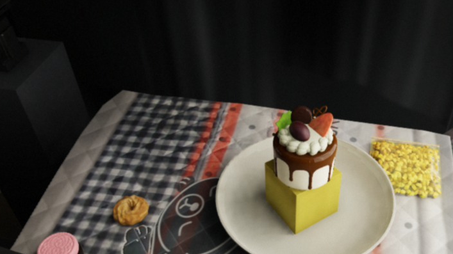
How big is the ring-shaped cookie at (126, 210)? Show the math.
Actual span ≈ 3.9 cm
Opposite edges: (112, 210), (147, 210)
Span in pixels = 147 − 112 = 35 px
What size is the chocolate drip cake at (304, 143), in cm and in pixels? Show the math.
Actual span ≈ 8.3 cm
Opposite edges: (303, 106), (307, 190)
Span in pixels = √((307 − 303)² + (190 − 106)²) = 84 px
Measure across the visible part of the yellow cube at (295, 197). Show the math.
Actual span ≈ 8.0 cm
Opposite edges: (266, 194), (338, 203)
Span in pixels = √((338 − 266)² + (203 − 194)²) = 73 px
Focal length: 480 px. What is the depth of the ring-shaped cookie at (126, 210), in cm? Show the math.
Depth = focal length × actual span ÷ span in pixels = 480 × 3.9 ÷ 35 = 53.5 cm
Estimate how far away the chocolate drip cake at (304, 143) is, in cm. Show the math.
Depth = focal length × actual span ÷ span in pixels = 480 × 8.3 ÷ 84 = 47.4 cm
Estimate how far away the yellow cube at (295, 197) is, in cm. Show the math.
Depth = focal length × actual span ÷ span in pixels = 480 × 8.0 ÷ 73 = 52.6 cm
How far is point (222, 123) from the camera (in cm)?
65.9
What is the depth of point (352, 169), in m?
0.576
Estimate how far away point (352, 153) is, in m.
0.581
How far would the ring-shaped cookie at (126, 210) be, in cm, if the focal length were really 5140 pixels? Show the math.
Depth = focal length × actual span ÷ span in pixels = 5140 × 3.9 ÷ 35 = 572.7 cm
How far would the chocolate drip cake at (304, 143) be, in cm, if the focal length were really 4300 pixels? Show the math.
Depth = focal length × actual span ÷ span in pixels = 4300 × 8.3 ÷ 84 = 424.9 cm
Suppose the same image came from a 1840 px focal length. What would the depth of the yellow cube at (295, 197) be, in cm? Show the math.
Depth = focal length × actual span ÷ span in pixels = 1840 × 8.0 ÷ 73 = 201.6 cm
